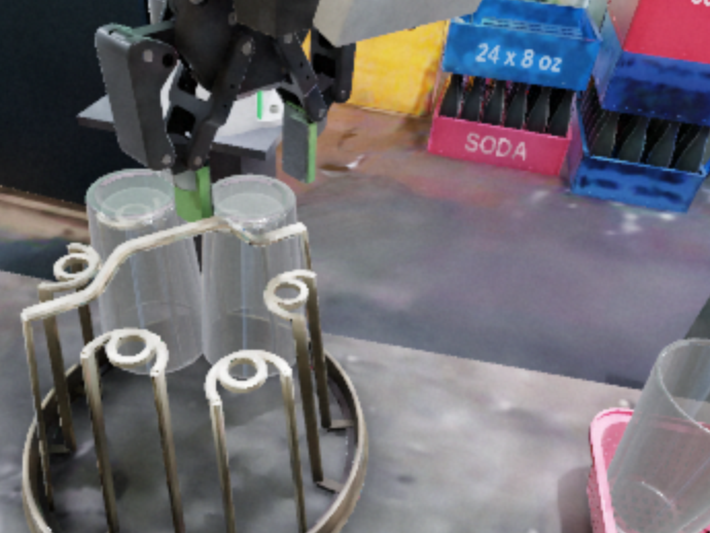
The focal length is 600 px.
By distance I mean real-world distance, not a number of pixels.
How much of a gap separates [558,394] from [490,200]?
3.949 ft

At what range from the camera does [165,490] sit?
0.361 metres

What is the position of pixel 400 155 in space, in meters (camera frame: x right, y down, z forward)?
(0.130, -0.320, 1.764)

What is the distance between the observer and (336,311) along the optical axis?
3.976 ft

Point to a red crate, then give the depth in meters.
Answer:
[690,5], 1.352 meters

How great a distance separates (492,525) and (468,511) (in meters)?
0.017

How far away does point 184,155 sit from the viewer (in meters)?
0.291

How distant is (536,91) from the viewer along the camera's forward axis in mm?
1790

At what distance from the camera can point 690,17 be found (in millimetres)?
1365

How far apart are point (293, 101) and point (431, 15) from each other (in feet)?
0.475

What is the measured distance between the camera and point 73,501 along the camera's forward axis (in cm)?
35.0

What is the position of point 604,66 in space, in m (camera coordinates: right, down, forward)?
(0.651, -0.519, 1.603)

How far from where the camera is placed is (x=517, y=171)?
1.743m

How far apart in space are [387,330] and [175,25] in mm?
959

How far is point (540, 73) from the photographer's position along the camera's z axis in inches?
62.95

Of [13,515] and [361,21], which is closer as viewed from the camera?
[361,21]
